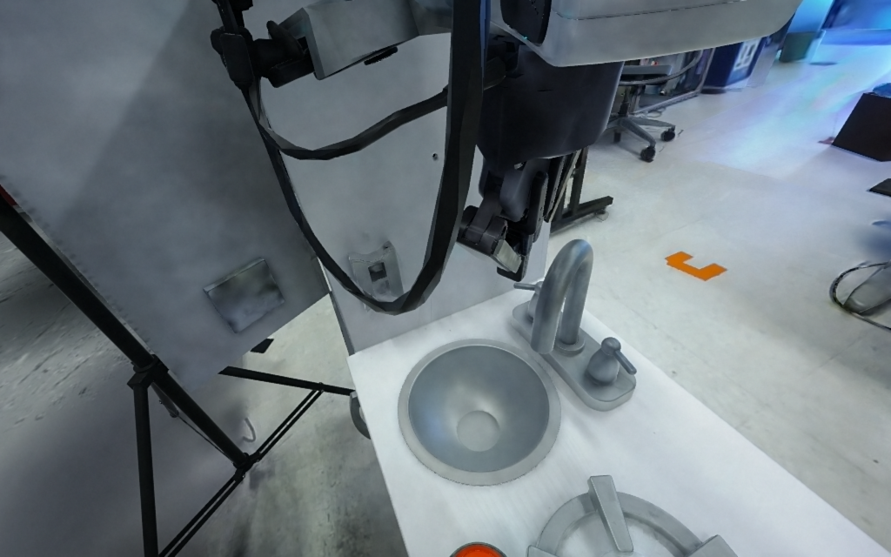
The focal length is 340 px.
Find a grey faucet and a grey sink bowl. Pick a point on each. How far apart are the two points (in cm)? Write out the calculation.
Grey faucet: at (571, 271), depth ≈ 25.9 cm
Grey sink bowl: at (443, 417), depth ≈ 39.8 cm
Difference across the image ≈ 19.5 cm
Depth difference = 39.8 − 25.9 = 13.9 cm
Straight-line distance = √(difference across the image² + depth difference²) = √(19.5² + 13.9²) = 23.9 cm
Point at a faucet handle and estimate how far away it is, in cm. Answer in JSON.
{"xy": [599, 360], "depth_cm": 32.8}
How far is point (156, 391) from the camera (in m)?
0.66
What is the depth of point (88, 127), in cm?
33.1
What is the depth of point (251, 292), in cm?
50.7
